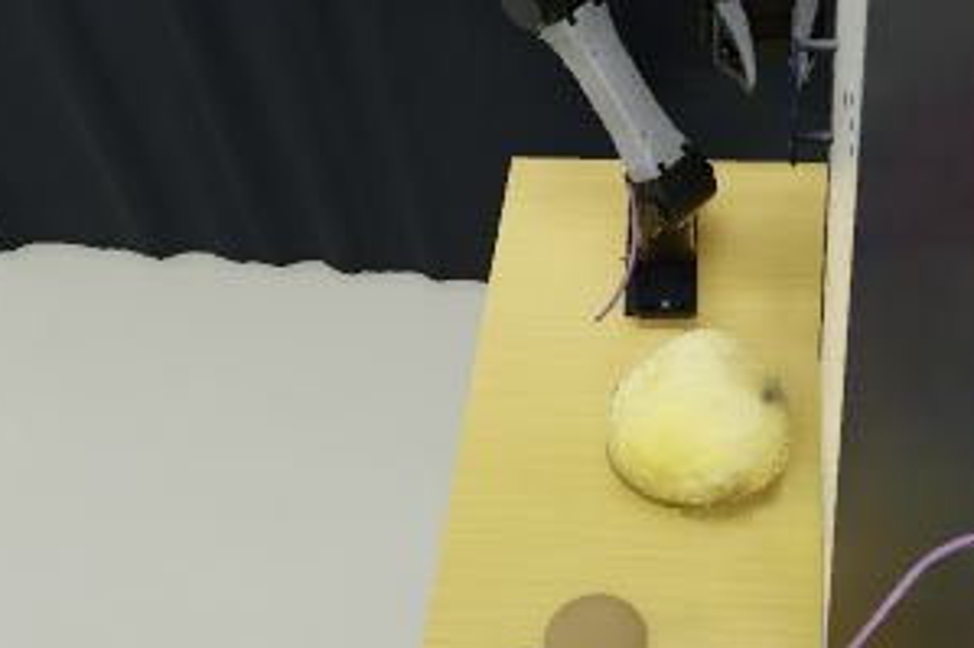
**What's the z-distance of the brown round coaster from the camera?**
4.9 feet

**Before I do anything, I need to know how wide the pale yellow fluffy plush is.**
0.6 feet

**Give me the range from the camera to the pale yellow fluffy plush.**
4.9 feet

